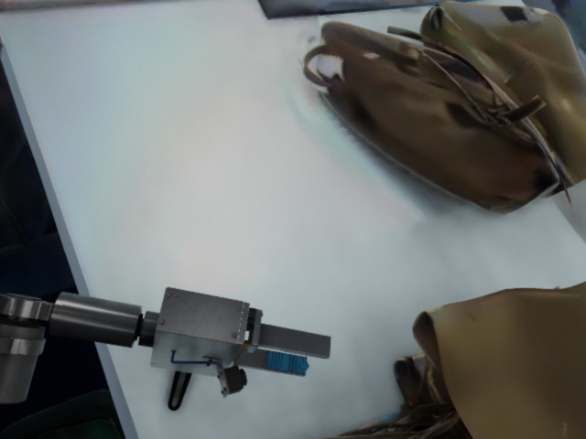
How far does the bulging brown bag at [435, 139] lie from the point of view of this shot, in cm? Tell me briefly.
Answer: About 83.7 cm from the camera.
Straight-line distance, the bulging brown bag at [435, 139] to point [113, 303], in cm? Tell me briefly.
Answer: Roughly 56.4 cm in a straight line.
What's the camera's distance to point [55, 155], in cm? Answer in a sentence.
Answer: I'd say 73.6 cm.
